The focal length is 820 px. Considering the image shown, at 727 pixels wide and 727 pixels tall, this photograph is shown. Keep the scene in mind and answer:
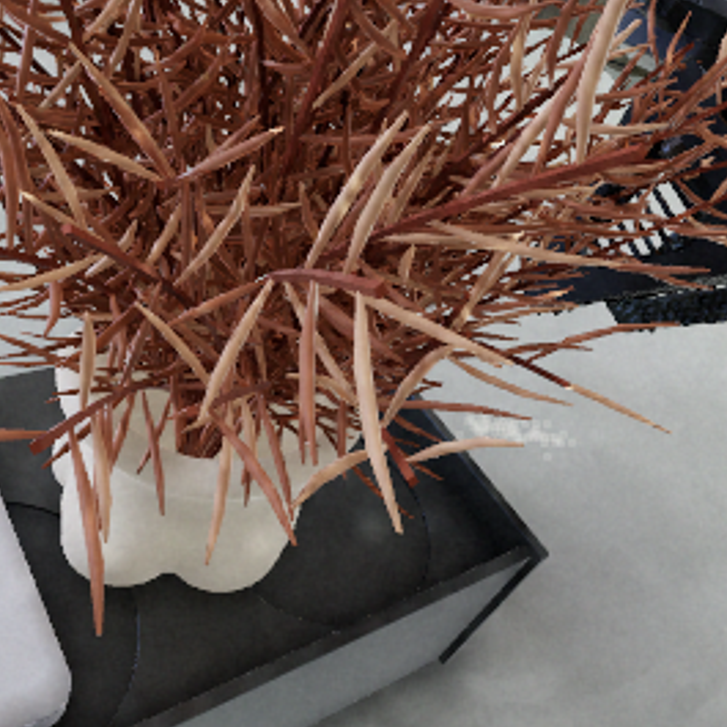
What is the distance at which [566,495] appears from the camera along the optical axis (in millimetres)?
452

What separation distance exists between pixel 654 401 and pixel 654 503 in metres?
0.087

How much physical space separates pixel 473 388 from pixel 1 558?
314mm

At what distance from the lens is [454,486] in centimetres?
32.5

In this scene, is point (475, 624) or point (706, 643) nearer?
point (475, 624)

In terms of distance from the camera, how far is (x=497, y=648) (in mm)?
371

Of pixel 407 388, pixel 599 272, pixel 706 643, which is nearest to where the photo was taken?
pixel 407 388

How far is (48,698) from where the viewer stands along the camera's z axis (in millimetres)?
201

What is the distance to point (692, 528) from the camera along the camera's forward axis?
1.544ft

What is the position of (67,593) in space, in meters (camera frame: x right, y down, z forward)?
(-0.088, 0.068, 0.239)

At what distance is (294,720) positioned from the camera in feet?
0.953

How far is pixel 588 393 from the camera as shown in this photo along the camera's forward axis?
0.572 feet

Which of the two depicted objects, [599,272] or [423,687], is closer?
[599,272]

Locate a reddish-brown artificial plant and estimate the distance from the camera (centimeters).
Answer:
[358, 212], 14.4 centimeters

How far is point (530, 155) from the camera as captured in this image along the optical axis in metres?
0.736

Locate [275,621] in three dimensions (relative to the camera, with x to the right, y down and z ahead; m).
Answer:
(-0.028, 0.079, 0.258)

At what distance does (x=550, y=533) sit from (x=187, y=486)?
270 millimetres
